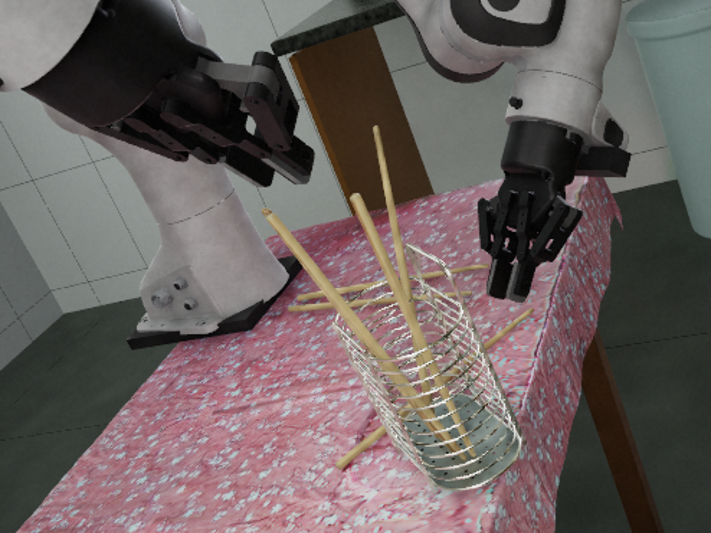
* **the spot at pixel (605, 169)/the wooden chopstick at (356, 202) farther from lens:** The spot at pixel (605, 169)
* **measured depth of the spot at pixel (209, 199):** 119 centimetres
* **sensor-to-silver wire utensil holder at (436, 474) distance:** 76 centimetres
